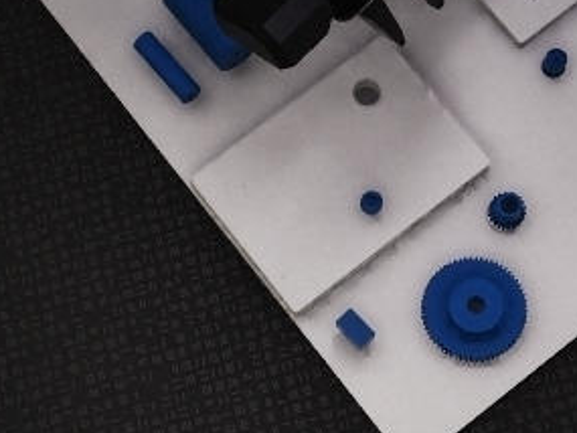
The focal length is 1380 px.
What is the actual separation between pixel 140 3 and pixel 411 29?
17.3 cm

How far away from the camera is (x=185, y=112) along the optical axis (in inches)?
33.78

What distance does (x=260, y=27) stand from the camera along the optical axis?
0.699 metres

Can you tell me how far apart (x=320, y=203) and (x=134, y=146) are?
12.5 centimetres

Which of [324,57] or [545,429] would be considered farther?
[324,57]

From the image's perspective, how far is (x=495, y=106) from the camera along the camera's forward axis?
2.794 feet

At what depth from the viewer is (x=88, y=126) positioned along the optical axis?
2.837ft

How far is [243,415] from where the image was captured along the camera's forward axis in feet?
2.678

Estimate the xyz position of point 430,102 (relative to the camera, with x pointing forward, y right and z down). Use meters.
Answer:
(0.840, 0.087, -0.070)

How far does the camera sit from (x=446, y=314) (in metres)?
0.811

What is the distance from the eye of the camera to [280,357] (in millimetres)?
824

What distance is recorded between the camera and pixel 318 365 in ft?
2.697

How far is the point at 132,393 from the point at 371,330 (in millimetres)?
149

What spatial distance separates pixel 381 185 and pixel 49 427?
24.5 cm

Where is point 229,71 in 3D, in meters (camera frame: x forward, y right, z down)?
(0.864, -0.037, -0.091)
